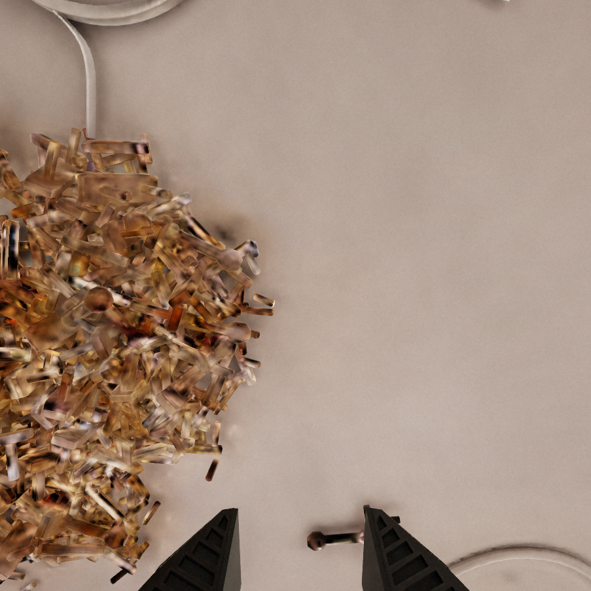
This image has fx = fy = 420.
range to the metal clasp located at (313, 540)	179 millimeters
the grey ring located at (144, 8) depth value	123 millimeters
estimated depth of the spot at pixel (479, 278)	153 millimeters
the spot at pixel (252, 313) depth estimate	150 millimeters
